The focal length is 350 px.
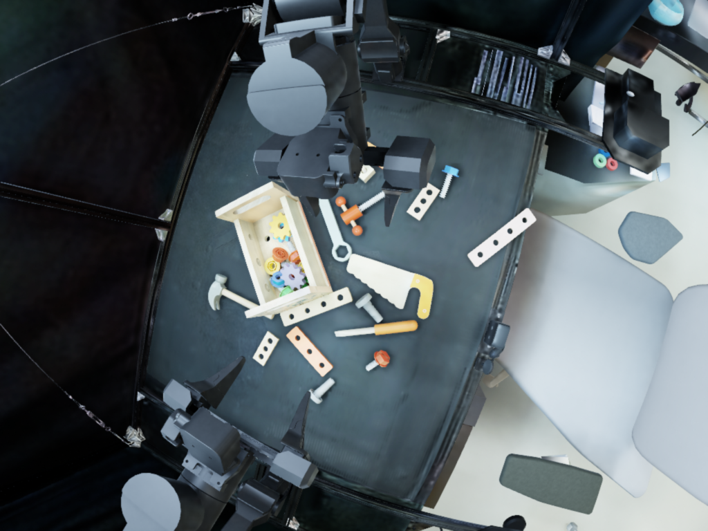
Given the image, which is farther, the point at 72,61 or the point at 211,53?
the point at 211,53

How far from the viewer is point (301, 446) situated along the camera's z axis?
1.167 feet

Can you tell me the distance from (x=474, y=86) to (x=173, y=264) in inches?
30.95

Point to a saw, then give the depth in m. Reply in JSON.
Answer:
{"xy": [367, 271], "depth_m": 0.661}

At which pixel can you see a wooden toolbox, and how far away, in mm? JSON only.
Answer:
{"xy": [261, 212], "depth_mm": 670}

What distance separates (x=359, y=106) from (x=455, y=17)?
0.637 metres

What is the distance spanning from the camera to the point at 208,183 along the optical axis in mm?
754

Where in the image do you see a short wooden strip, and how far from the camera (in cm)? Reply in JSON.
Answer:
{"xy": [429, 198], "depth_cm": 64.2}

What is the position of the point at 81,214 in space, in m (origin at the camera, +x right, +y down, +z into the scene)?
(-0.508, -0.095, 0.517)

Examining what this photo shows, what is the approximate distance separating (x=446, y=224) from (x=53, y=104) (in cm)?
73.3

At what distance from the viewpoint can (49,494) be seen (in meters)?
0.433

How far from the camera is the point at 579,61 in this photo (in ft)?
1.947

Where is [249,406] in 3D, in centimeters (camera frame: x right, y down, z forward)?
(-23.0, 30.9, 70.8)

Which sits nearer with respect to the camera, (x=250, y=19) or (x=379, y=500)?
(x=379, y=500)

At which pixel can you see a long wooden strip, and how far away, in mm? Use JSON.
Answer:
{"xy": [314, 306], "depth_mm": 680}

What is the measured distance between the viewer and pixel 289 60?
0.192 metres

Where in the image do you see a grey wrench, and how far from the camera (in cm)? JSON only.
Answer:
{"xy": [337, 236], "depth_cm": 67.2}

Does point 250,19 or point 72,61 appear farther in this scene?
point 250,19

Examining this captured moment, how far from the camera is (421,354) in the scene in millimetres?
638

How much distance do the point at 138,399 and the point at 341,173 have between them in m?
0.851

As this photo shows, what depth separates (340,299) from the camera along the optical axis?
2.215 ft

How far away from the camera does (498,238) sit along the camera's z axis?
2.007 ft
